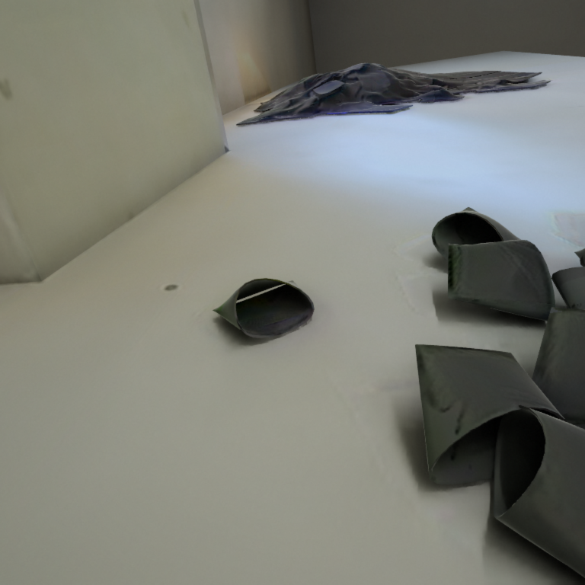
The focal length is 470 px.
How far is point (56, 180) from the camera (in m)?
0.32
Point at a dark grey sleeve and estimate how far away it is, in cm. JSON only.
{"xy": [283, 314], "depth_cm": 21.4}
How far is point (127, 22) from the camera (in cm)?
42.0
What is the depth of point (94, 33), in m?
0.37
